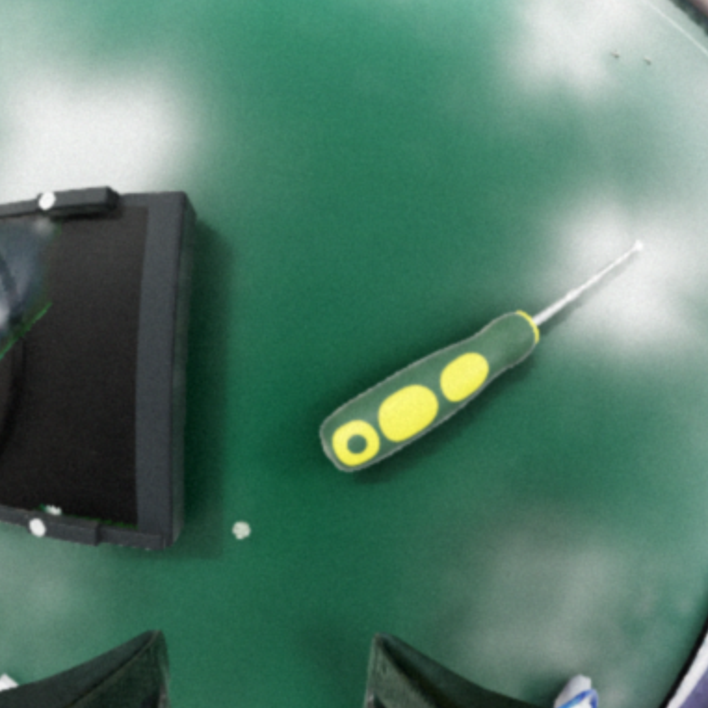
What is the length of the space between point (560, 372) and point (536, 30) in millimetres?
168

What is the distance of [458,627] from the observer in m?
0.136

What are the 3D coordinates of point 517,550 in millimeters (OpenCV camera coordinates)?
(66, 74, 140)

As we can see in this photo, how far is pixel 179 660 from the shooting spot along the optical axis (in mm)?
116

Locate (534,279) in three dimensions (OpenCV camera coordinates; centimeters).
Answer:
(6.7, -2.7, 14.3)

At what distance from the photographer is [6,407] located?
0.285 feet

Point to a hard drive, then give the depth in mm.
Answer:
[86, 437], 94 mm

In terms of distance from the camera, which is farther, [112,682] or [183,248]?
[183,248]

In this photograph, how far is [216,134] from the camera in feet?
0.403

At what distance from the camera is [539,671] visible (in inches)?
5.69

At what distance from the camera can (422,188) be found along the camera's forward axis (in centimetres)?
13.5

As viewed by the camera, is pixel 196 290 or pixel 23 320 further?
pixel 196 290

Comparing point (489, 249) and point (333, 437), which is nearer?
point (333, 437)

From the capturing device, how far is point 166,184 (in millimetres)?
119

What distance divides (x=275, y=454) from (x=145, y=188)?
98 mm

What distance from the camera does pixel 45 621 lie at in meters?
0.105

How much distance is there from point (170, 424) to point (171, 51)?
14.2cm

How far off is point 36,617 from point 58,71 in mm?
229
